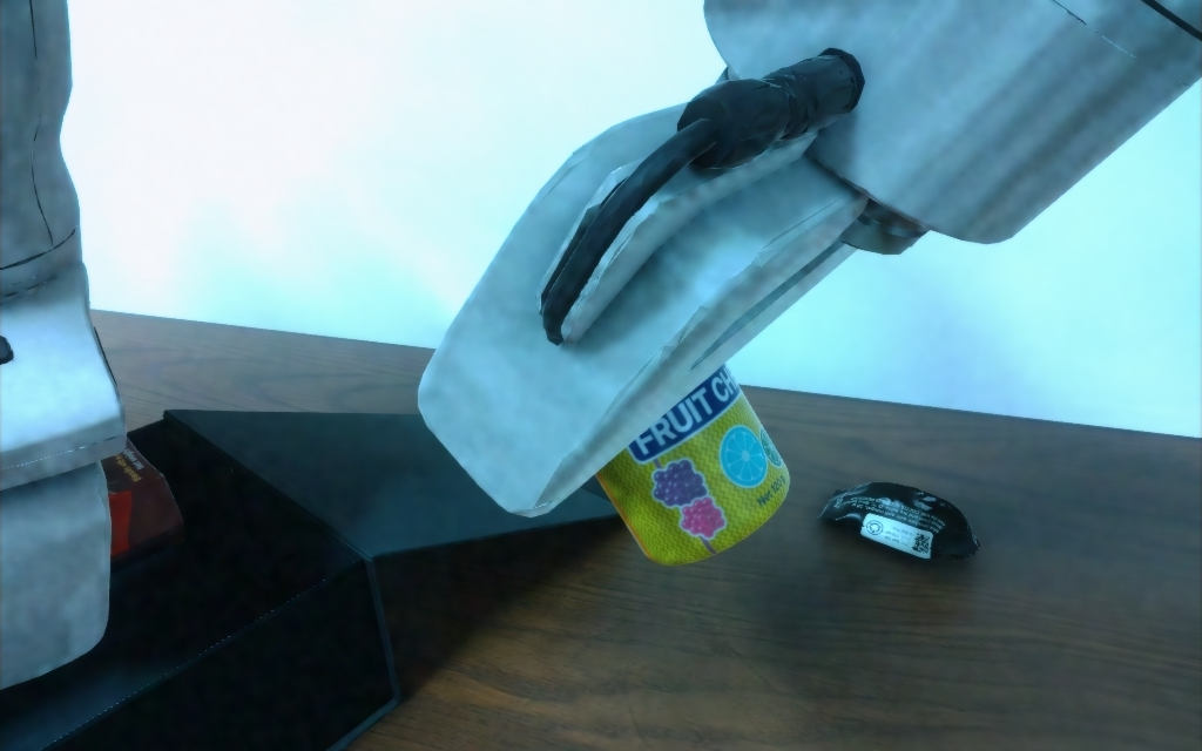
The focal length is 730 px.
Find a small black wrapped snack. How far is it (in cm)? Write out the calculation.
Pixel: (902, 519)
Edges: (835, 492), (977, 547)
Apparent size = √((977 - 835)² + (547 - 492)²) = 152 px
Physical size ≈ 8.2 cm
Distance from the camera = focal length × physical size / apparent size = 730 × 8.2 / 152 = 39.4 cm
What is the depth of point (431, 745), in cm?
30.3
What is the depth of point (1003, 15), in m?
0.111
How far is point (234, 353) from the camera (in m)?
0.687
